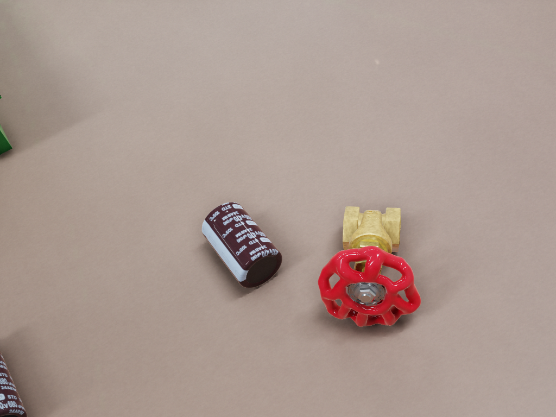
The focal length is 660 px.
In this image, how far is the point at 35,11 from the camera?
599mm

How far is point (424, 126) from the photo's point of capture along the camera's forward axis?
0.452m

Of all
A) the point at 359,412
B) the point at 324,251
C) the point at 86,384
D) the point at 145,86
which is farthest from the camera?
the point at 145,86

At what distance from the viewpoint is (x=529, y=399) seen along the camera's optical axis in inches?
13.14

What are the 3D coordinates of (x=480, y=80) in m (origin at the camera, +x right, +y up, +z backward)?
(0.145, 0.092, -0.471)

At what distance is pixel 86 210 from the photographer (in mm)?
449

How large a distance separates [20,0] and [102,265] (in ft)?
1.070

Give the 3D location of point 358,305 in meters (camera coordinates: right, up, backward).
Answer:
(0.043, -0.052, -0.349)

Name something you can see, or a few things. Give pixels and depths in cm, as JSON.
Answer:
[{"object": "brass valve", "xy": [361, 242], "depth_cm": 36.7}]

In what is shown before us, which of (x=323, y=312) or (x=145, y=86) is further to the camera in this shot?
(x=145, y=86)

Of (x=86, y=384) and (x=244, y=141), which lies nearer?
(x=86, y=384)

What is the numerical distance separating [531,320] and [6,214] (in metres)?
0.346

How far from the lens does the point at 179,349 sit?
1.236ft

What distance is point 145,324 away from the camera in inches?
15.33

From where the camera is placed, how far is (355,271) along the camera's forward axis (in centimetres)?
33.6

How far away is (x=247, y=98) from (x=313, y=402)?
238mm

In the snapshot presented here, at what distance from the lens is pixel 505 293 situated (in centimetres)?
37.0

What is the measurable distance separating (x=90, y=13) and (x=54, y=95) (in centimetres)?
10.4
